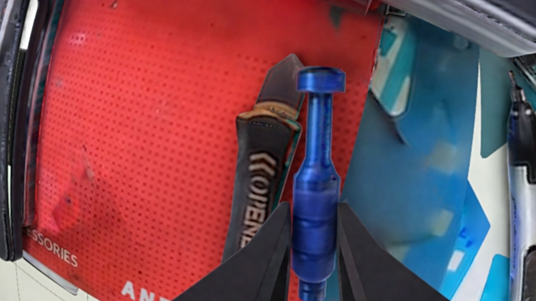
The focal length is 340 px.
Q: wrist cam: the black phone at pixel <16, 130> above or below the jaws' center line, how far
Tell me briefly.
A: Offset is 0.012 m up.
Q: Give me the side offset to the black phone at pixel <16, 130>, measured from the fingertips. Tell me briefly.
A: Should be 0.161 m to the left.
Q: After going 0.05 m forward, am I still short of the black phone at pixel <16, 130>? True or false?
A: false
